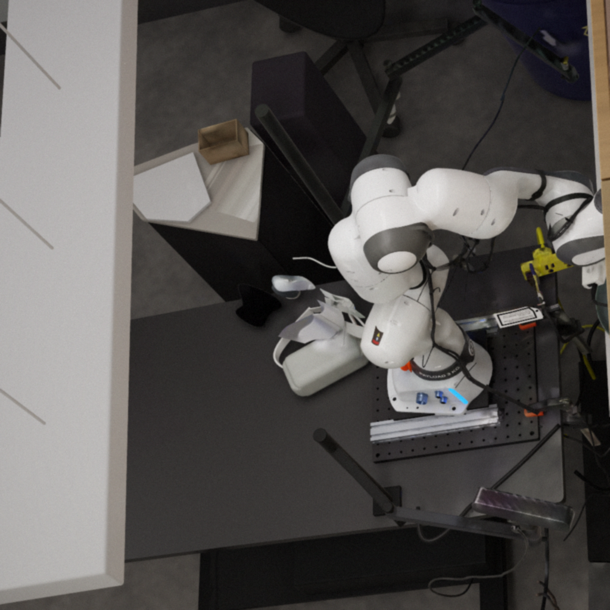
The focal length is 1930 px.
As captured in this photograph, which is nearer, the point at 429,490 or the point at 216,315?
the point at 429,490

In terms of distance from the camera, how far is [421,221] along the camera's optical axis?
130.66 inches

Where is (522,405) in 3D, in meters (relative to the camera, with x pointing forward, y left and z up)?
(3.802, -0.430, -0.198)

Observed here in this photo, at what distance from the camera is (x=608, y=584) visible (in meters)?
4.419

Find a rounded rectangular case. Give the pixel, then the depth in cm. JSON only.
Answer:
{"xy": [326, 353], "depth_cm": 402.8}

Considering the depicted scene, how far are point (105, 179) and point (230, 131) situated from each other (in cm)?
206.6

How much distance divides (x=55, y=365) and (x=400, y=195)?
114.3cm

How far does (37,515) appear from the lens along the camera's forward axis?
7.362 ft

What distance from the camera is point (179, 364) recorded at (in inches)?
167.31

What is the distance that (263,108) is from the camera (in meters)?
3.551

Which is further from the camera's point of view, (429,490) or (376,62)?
(376,62)

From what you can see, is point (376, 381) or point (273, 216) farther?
point (273, 216)

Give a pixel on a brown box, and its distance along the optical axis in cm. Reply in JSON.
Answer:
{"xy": [224, 148], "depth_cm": 442.7}

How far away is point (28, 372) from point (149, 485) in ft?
6.015

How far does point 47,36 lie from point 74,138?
0.179 m

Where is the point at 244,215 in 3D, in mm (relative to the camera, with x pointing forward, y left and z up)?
(4389, 138, 203)

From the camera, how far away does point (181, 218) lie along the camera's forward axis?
4.444 metres

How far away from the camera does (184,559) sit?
4928 millimetres

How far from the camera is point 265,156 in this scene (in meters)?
4.452
